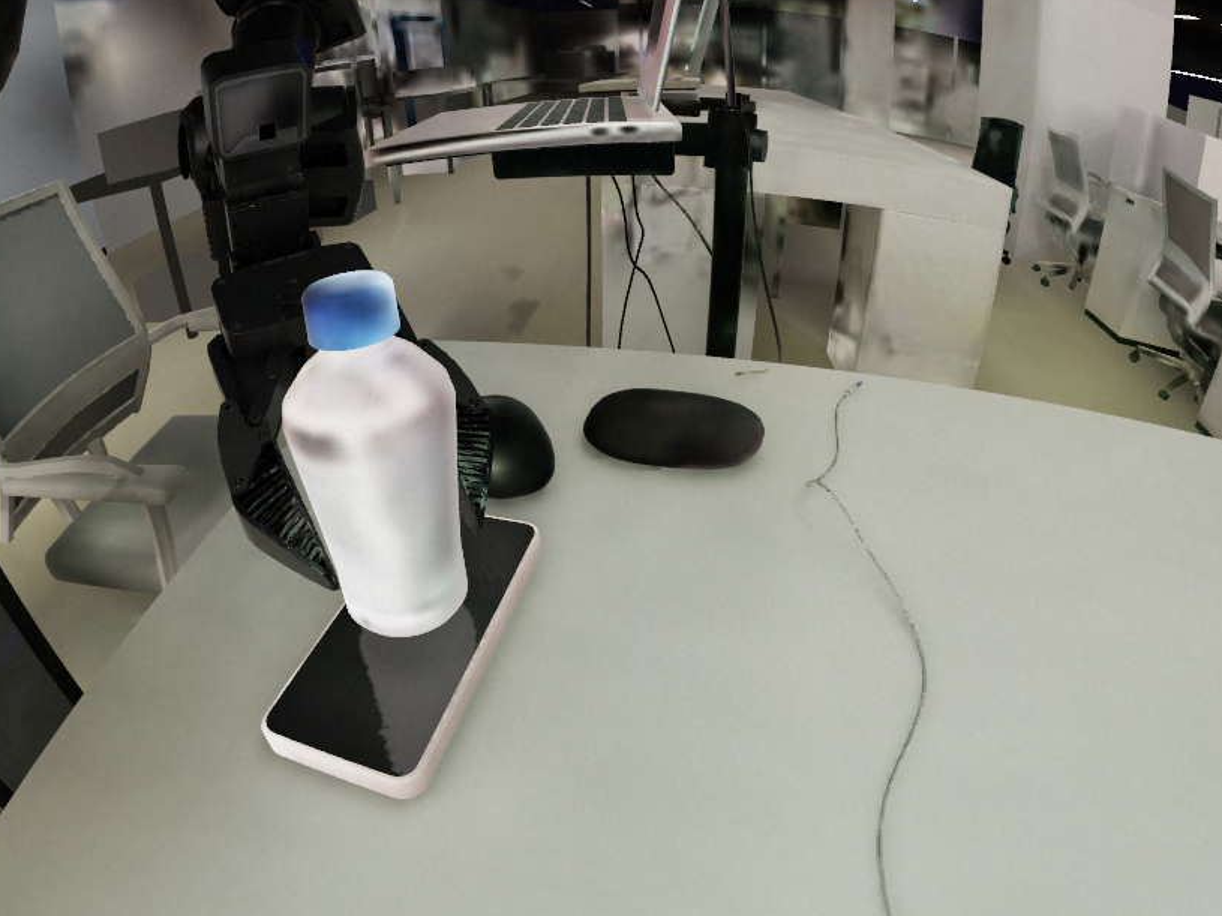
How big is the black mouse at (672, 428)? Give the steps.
Physical span ≈ 11.6 cm
Edges: (585, 420), (762, 438)
Span in the image = √((762 - 585)² + (438 - 420)²) = 178 px
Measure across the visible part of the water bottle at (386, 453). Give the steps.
Physical span ≈ 5.9 cm
Edges: (293, 459), (457, 449)
Span in the image = √((457 - 293)² + (459 - 449)²) = 164 px
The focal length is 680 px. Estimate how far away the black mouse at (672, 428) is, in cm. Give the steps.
Depth = focal length · physical span / span in the image = 680 · 11.6 / 178 = 44.3 cm
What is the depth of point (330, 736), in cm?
25.8
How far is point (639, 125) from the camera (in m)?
0.48
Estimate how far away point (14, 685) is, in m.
0.46
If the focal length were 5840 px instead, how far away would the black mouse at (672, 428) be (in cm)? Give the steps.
Depth = focal length · physical span / span in the image = 5840 · 11.6 / 178 = 380.6 cm
